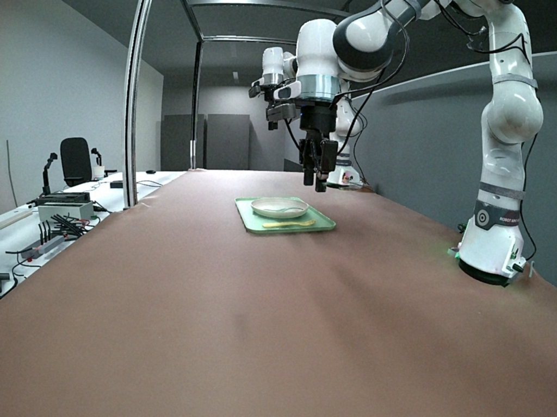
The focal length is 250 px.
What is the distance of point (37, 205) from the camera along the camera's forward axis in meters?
0.76

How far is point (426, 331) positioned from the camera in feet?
0.92

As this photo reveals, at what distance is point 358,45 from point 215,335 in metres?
0.46

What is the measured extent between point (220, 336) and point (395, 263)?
1.326ft

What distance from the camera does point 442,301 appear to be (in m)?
0.35

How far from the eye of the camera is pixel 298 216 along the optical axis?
803 millimetres

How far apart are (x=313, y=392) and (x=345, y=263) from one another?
0.33 meters

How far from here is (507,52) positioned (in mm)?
275

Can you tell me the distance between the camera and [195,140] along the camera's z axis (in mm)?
1864

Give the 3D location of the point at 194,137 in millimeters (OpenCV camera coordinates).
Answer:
(-685, -583, 1869)

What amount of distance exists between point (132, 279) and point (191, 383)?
0.822ft

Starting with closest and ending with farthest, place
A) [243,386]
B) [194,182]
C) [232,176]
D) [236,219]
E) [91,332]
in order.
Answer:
[243,386]
[91,332]
[236,219]
[194,182]
[232,176]

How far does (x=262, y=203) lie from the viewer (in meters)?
0.89

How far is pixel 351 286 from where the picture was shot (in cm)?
41.0

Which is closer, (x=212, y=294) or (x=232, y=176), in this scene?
(x=212, y=294)

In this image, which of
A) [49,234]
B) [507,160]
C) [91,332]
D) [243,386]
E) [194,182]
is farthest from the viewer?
[194,182]

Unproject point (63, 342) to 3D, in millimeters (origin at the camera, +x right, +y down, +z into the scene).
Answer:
(-280, 176, 199)

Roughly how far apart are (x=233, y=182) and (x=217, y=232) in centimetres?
81.2

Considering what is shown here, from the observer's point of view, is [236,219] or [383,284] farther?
[236,219]

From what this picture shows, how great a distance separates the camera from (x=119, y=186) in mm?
1187

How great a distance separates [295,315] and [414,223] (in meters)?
0.67

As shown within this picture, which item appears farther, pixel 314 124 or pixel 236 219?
pixel 236 219

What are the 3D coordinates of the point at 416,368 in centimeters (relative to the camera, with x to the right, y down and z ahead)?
(16.7, 19.3, 21.9)
